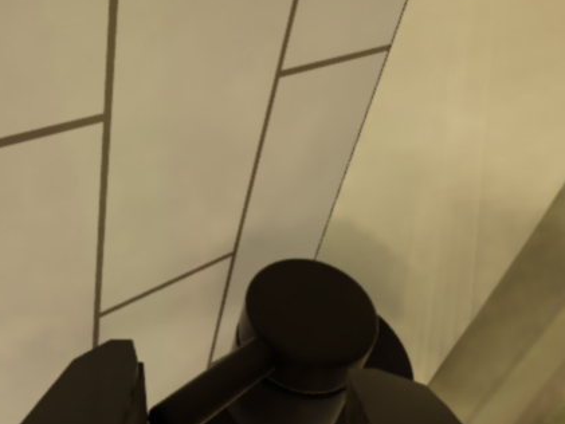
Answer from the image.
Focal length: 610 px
The real-world distance between point (124, 392) and point (269, 306) is approximately 41 millimeters.
The camera depth at point (99, 353) is 101 millimeters.
Relative to the camera, point (269, 306) sits at a depth of 127 millimeters.
